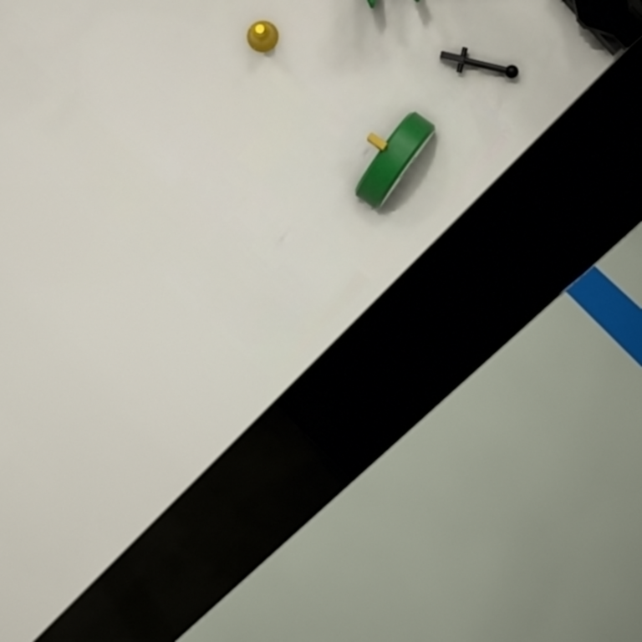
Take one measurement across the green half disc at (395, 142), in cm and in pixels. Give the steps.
Real span: about 8.7 cm
Opposite edges: (356, 196), (417, 112)
Span in pixels = sqrt((417 - 356)^2 + (196 - 112)^2) = 104 px
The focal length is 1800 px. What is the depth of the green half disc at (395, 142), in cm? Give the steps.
Depth = focal length * real span / span in pixels = 1800 * 8.7 / 104 = 150.6 cm
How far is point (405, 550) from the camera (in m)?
1.536
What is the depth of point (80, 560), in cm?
156.3
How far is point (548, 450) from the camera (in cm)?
152.6
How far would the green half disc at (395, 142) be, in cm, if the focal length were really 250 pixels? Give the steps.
Depth = focal length * real span / span in pixels = 250 * 8.7 / 104 = 20.9 cm
